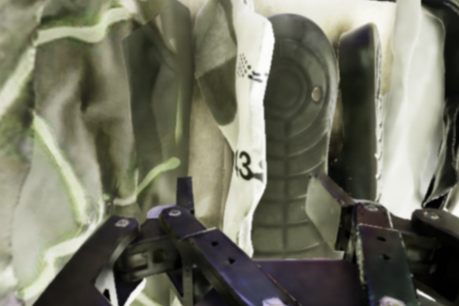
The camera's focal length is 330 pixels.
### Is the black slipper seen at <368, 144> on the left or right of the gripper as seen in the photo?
right

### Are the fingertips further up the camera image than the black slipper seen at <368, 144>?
no

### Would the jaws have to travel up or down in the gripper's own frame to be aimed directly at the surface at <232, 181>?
down

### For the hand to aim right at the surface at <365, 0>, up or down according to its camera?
up

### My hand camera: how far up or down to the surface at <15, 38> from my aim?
up by 7.1 cm

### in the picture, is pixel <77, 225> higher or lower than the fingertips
lower

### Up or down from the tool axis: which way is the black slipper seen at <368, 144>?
down

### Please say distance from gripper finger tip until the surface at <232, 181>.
roughly 5.3 cm

